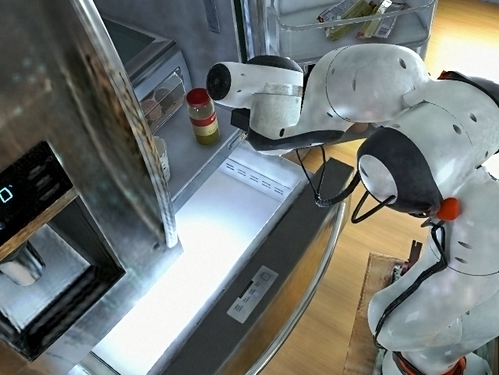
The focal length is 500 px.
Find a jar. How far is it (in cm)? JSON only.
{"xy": [206, 129], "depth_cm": 134.5}
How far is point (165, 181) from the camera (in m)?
0.926
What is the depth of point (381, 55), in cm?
62.8
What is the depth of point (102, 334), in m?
1.101
